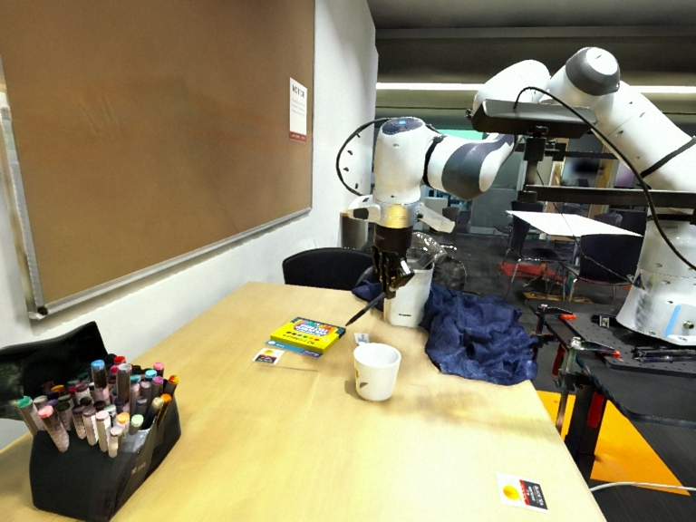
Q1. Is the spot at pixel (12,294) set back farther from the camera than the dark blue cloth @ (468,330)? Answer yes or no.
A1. no

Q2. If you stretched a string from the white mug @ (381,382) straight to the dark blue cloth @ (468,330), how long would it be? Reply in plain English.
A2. The distance from the white mug @ (381,382) to the dark blue cloth @ (468,330) is 28.2 centimeters.

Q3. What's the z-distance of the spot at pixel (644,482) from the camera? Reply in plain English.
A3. The camera is separated from the spot at pixel (644,482) by 149.9 centimeters.

